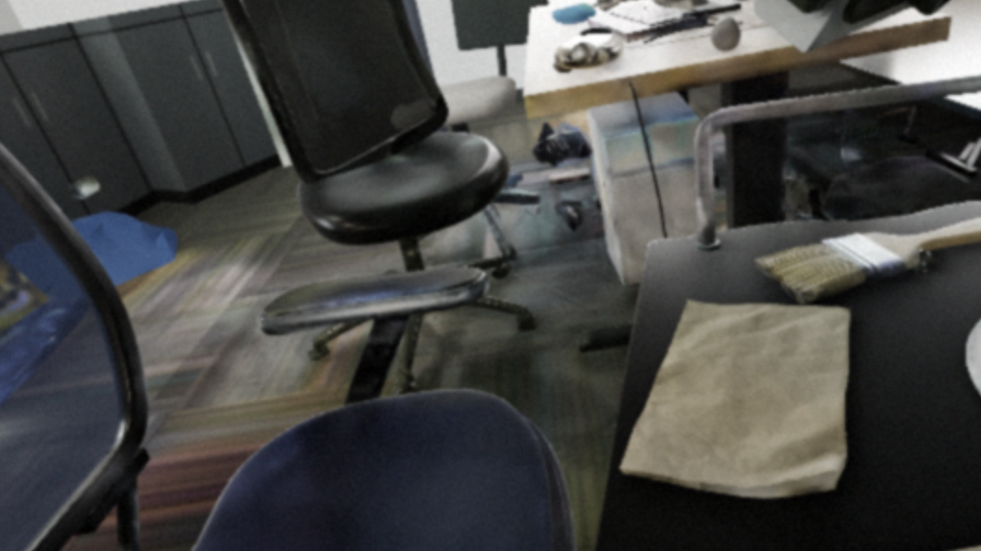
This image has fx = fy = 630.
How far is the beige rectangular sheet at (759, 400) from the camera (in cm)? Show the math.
Actual size ≈ 10.4 cm
Endpoints: (650, 395), (844, 404)
Size in the image = √((844 - 650)² + (404 - 395)²) = 194 px
Depth = focal length · actual size / size in the image = 630 · 10.4 / 194 = 33.8 cm
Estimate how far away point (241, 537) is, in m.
0.601
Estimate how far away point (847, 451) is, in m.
0.314
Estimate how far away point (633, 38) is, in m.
1.370
